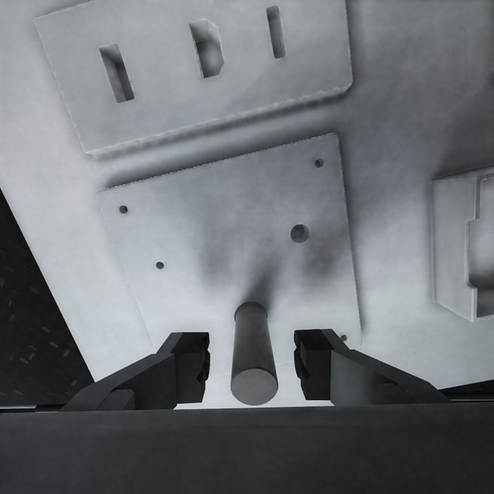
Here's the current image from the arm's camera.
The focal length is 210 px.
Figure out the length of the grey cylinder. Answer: 44 mm.
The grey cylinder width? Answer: 15 mm.
